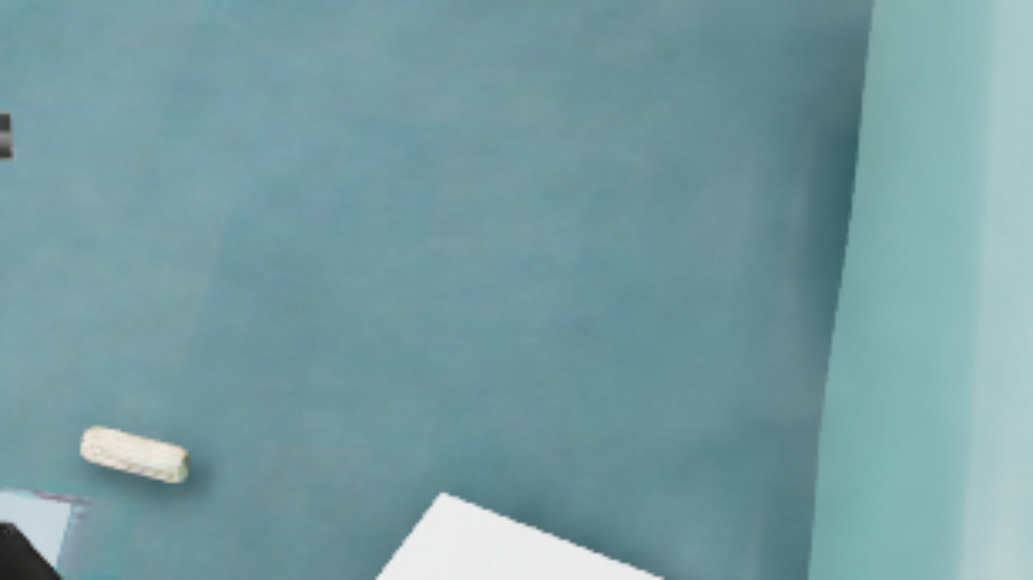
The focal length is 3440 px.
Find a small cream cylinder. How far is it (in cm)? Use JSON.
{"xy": [145, 457], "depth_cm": 75.6}
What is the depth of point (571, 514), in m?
0.742
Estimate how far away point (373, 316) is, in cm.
78.8
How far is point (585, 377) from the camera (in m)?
0.769
